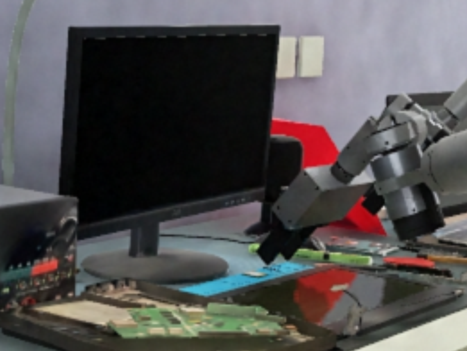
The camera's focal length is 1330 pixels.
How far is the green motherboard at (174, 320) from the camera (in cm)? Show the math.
Real span ≈ 21.4 cm
Edges: (109, 321), (286, 319)
Span in pixels = sqrt((286 - 109)^2 + (321 - 319)^2) = 177 px
Depth = focal length * real span / span in pixels = 1330 * 21.4 / 177 = 160.8 cm
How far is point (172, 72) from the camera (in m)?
1.942
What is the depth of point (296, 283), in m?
1.939
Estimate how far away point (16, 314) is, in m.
1.640
